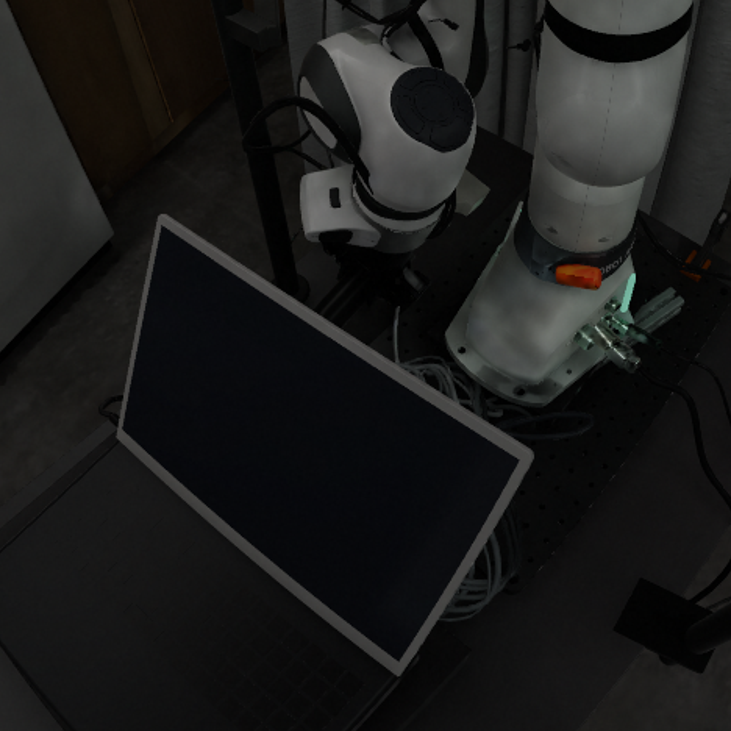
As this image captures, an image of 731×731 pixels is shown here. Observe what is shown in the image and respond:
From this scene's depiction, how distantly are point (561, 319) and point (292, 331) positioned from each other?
325mm

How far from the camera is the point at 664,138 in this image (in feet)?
1.651

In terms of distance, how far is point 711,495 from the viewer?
0.766 metres

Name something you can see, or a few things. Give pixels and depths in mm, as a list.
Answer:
- laptop (227, 550): 643 mm

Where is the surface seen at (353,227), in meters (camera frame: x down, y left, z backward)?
(-0.122, 0.010, -0.674)

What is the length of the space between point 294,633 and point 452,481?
8.25 inches

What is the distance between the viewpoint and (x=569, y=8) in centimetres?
48.3

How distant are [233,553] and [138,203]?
5.793ft

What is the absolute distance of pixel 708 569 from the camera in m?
1.550

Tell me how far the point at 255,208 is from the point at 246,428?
1640 millimetres

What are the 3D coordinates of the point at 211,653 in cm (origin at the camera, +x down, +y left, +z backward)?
(24.1, 11.8, -59.7)

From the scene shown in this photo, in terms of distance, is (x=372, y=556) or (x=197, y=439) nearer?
(x=372, y=556)

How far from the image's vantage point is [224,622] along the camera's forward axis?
61.0 centimetres

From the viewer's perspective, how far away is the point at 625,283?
769mm

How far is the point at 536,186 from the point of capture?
2.270ft

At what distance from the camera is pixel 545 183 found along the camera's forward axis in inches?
26.38
